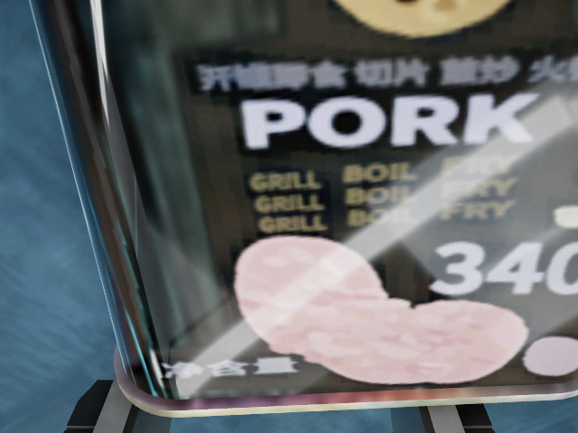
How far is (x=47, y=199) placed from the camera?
0.388 feet

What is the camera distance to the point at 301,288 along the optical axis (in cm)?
7.1

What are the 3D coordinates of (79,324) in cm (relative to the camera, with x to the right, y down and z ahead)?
(-5.9, 3.0, 14.0)

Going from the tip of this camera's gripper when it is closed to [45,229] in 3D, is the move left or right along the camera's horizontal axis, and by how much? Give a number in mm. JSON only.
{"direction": "left", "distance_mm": 59}

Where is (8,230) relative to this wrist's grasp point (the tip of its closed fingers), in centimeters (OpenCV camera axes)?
(-6.8, -3.4, 2.0)

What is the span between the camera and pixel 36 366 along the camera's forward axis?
0.15 metres

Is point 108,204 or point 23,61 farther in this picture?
point 23,61

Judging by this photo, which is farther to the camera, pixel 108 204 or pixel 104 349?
pixel 104 349

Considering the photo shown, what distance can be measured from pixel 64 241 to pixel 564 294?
0.361ft

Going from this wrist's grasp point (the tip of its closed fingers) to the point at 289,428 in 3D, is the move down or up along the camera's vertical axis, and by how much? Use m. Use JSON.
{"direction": "down", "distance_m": 0.034}

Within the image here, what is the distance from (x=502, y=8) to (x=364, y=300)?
4.2cm

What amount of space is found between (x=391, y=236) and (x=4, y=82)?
0.09m

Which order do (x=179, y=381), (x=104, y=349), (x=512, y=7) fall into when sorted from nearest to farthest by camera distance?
(x=512, y=7) < (x=179, y=381) < (x=104, y=349)

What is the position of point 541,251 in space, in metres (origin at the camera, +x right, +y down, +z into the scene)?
(0.035, 0.005, 0.069)

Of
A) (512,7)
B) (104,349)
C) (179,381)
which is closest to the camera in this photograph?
(512,7)

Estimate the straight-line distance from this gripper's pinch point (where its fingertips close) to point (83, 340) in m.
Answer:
0.07

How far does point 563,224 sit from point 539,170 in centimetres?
1.0

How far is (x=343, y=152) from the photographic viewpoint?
0.06 m

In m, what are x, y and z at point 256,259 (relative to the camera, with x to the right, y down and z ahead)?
(-0.004, 0.006, 0.068)

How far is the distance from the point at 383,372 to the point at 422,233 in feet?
0.10

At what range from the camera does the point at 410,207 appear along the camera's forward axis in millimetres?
64

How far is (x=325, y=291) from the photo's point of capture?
0.236 ft

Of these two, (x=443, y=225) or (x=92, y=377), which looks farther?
(x=92, y=377)

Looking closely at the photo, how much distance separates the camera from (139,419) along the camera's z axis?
87 millimetres

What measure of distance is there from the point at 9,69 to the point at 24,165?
22mm

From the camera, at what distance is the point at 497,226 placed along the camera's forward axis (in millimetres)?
66

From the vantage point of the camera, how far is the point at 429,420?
8.5 centimetres
